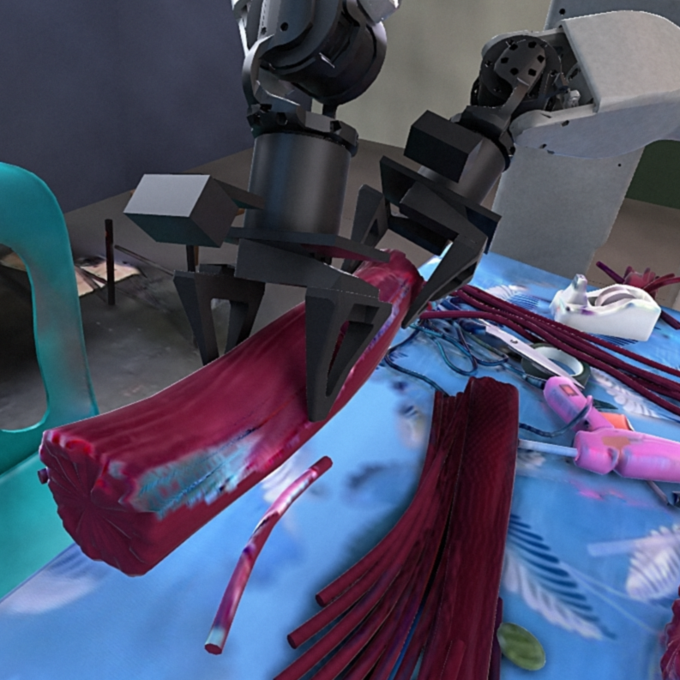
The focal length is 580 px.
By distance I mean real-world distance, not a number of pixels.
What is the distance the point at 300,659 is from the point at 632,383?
0.401 m

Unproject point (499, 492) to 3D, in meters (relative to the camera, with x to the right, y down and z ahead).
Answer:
(0.106, 0.101, 0.392)

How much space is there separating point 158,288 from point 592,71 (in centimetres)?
179.1

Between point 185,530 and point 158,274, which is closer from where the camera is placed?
point 185,530

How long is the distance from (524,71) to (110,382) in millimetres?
1407

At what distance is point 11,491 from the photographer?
2.449 ft

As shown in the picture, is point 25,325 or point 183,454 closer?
point 183,454

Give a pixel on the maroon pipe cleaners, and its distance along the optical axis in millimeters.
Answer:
(581, 357), 563 millimeters

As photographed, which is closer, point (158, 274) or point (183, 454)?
point (183, 454)

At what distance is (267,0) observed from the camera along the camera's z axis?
12.01 inches

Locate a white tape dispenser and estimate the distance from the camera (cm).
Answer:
(628, 306), 62.7 cm

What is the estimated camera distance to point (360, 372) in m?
0.360

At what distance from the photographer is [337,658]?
0.972 ft

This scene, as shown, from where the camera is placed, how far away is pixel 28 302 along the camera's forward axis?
72.46 inches

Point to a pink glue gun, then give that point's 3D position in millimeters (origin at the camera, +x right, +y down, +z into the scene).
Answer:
(646, 454), at (228, 85, 442)

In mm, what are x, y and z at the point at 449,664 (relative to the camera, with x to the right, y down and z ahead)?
(54, 159, 293)

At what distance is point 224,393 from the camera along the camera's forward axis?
30.9 centimetres

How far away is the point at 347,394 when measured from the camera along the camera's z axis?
0.350m

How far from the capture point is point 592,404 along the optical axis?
48.4cm

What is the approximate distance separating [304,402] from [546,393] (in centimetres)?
27.9
